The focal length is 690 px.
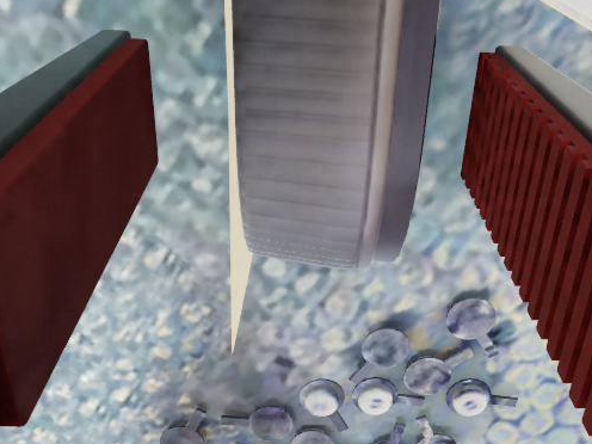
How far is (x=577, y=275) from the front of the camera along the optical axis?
70mm

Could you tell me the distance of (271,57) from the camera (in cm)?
10.7

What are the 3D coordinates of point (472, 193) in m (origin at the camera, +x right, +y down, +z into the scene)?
(0.030, -0.004, 0.116)

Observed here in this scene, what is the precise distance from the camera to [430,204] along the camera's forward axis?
0.662 ft

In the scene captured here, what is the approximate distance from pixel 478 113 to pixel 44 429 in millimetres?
196

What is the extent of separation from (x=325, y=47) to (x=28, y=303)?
0.197 feet

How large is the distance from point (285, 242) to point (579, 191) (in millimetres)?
66

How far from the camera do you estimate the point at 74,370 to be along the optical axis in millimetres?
231

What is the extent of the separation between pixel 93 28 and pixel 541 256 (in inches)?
5.46

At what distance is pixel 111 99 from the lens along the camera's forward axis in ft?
0.312

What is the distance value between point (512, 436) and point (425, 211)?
0.316 ft

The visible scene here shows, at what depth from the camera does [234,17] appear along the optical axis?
10.7 centimetres

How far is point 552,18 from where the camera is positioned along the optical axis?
7.04 inches

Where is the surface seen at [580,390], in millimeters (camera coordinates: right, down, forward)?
(29, 17, 67)

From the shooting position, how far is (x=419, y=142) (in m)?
0.112

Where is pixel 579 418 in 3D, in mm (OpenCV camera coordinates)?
(100, 69, 234)

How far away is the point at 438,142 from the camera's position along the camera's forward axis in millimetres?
193

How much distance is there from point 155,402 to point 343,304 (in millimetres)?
75
